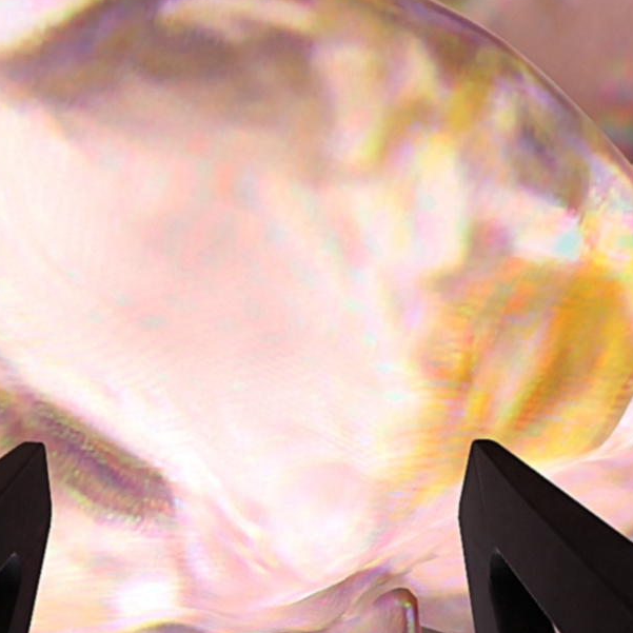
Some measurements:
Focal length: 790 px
Please verify whether the lens is less than 9 inches from the surface at (x=435, y=154).
Yes
Estimate the camera's range to the surface at (x=194, y=119). Use inches.
3.7
Please tell me the depth of the surface at (x=251, y=11) as seen from the camera. Use inches.
3.7
Using depth, how far is the surface at (x=477, y=519) from the surface at (x=426, y=584) in inches?
3.3
Is the surface at (x=426, y=584) or is the surface at (x=438, y=369) the farther one from the camera?
surface at (x=426, y=584)
At what distance from the camera does the surface at (x=62, y=362) appear in inches?
4.7
Distance from the surface at (x=438, y=369) to the surface at (x=62, y=362) in inches?
2.2
